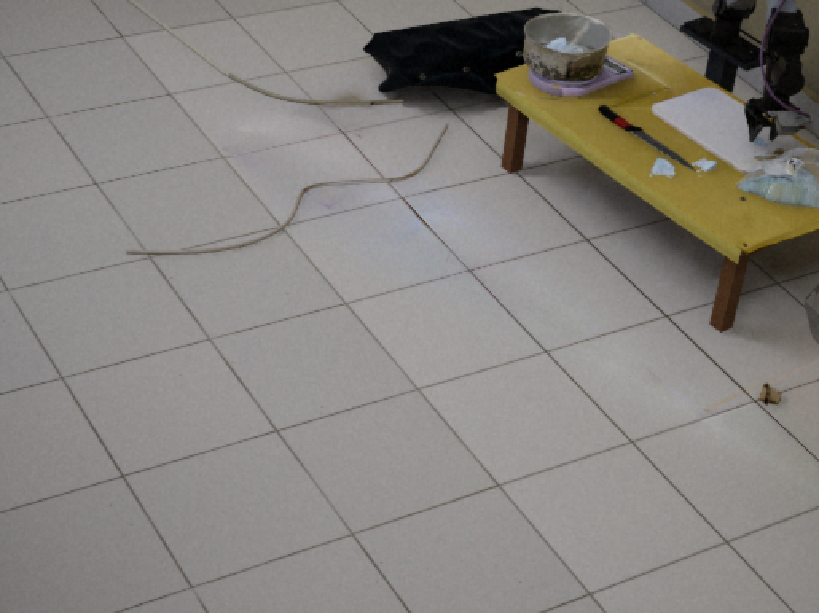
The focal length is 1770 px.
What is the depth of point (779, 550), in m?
3.188
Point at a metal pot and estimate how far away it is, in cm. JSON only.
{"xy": [574, 64], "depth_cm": 390.4}
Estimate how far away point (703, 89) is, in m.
4.036
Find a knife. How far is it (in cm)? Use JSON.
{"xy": [642, 136], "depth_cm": 384.0}
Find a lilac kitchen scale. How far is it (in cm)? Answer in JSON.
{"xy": [614, 70], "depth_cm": 403.1}
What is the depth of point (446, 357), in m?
3.531
